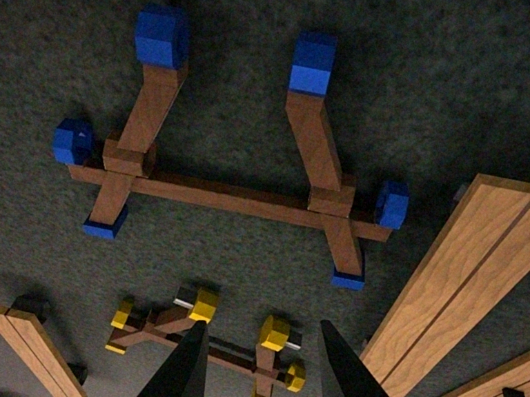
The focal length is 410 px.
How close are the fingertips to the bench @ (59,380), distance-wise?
Close to 27.7cm.
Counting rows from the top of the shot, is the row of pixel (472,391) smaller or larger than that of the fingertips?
The row number is larger for pixel (472,391).
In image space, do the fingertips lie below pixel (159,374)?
No.
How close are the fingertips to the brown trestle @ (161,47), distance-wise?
Close to 8.4cm.
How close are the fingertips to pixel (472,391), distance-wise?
Close to 18.9cm.
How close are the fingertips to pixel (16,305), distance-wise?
Close to 21.4cm.
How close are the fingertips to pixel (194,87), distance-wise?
Close to 8.0cm.
